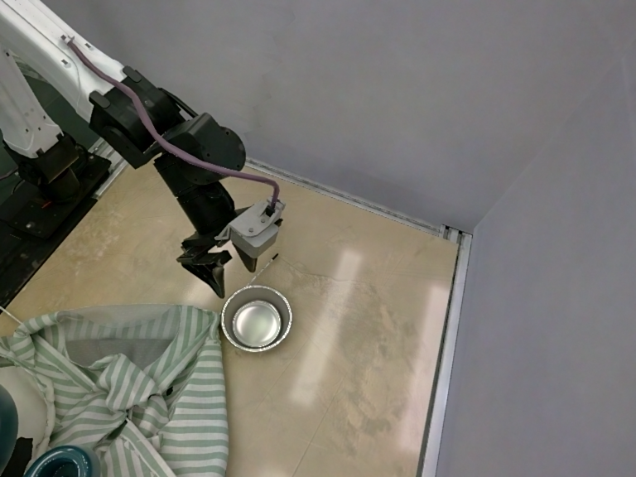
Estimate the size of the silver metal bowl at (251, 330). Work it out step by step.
Physical span ≈ 11.8 cm
Edges: (220, 318), (292, 318)
Span in pixels = 292 − 220 = 72 px
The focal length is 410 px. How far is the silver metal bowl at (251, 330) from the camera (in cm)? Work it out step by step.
Distance from the camera = focal length × physical span ÷ span in pixels = 410 × 11.8 ÷ 72 = 67.2 cm
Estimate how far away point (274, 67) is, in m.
0.74
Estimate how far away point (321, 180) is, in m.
0.94
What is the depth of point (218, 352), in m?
0.64
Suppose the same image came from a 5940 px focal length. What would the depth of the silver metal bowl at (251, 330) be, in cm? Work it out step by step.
Distance from the camera = focal length × physical span ÷ span in pixels = 5940 × 11.8 ÷ 72 = 973.5 cm
